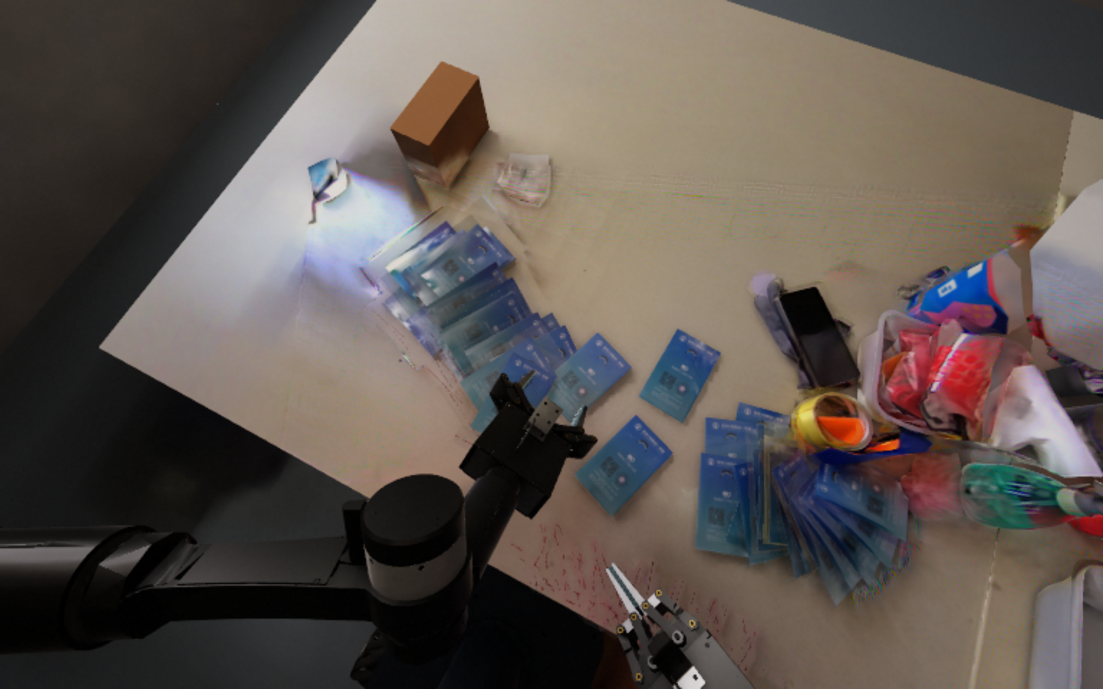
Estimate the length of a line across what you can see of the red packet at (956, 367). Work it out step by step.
Physical span: about 14.5 cm
Edge pixels: (934, 431), (970, 331)
Apparent span = sqrt((970 - 934)^2 + (431 - 331)^2) = 106 px
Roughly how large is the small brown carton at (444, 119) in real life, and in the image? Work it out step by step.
Physical span: about 19.7 cm
Edge pixels: (410, 169), (476, 75)
Apparent span = sqrt((476 - 410)^2 + (169 - 75)^2) = 115 px
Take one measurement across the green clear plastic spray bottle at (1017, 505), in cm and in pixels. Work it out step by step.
Physical span: about 8.1 cm
Edge pixels: (1016, 529), (1019, 468)
Apparent span = sqrt((1019 - 1016)^2 + (529 - 468)^2) = 61 px
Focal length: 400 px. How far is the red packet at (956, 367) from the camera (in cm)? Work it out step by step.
Distance = focal length * physical span / apparent span = 400 * 14.5 / 106 = 54.7 cm
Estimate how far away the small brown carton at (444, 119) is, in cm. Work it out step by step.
Distance = focal length * physical span / apparent span = 400 * 19.7 / 115 = 68.5 cm
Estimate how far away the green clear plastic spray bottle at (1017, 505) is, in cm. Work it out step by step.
Distance = focal length * physical span / apparent span = 400 * 8.1 / 61 = 53.1 cm
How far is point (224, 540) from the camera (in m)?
1.28
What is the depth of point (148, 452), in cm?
136.1
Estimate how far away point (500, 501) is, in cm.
35.3
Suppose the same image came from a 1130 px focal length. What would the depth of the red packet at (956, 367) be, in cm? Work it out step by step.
Distance = focal length * physical span / apparent span = 1130 * 14.5 / 106 = 154.6 cm
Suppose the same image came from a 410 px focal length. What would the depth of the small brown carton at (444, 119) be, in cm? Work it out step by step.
Distance = focal length * physical span / apparent span = 410 * 19.7 / 115 = 70.2 cm
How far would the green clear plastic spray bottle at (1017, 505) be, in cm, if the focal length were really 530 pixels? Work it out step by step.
Distance = focal length * physical span / apparent span = 530 * 8.1 / 61 = 70.4 cm
